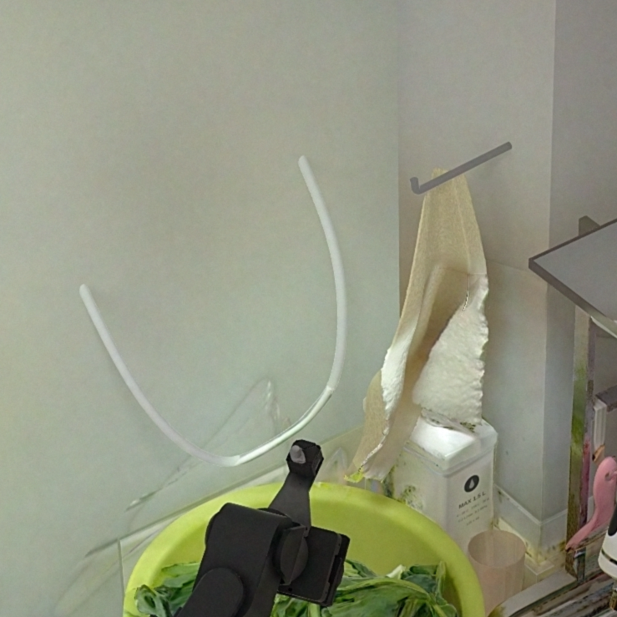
The beige towel at (445, 316) to the pink peeler at (593, 531), how far in feet?
=> 0.9 feet
Pixel (595, 284) to pixel (351, 493), how far in feet?
=> 1.6 feet
Pixel (576, 327) to pixel (400, 420), how far in feet?
=> 0.8 feet
